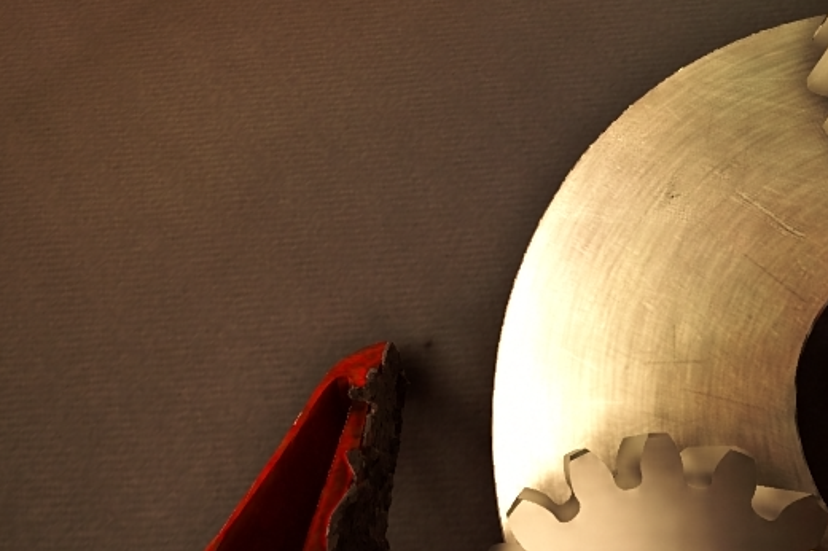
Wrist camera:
Q: Is the gripper going to be short of the surface at (x=0, y=101) even after moving 0.09 metres in the direction it points?
A: no
Q: Is the gripper going to be short of the surface at (x=190, y=120) even after moving 0.02 metres in the direction it points?
A: yes
Q: Work out how much the end effector should move sideways and vertically to point at the surface at (x=0, y=101). In metres, please. Answer in a sentence.
A: Aiming the tool tip at the surface at (x=0, y=101) without moving forward requires 0.115 metres left and 0.030 metres up.
Q: Determine the left-right offset of the surface at (x=190, y=120) from the fingertips. In metres, please. Answer in a sentence.
A: The lateral offset of the surface at (x=190, y=120) from the gripper fingertips is 0.077 metres left.
Q: Camera frame question: should the TCP go up or down to point at the surface at (x=190, y=120)? Answer in a sentence.
A: Seen from the hand camera, aiming at the surface at (x=190, y=120) calls for a shift up.
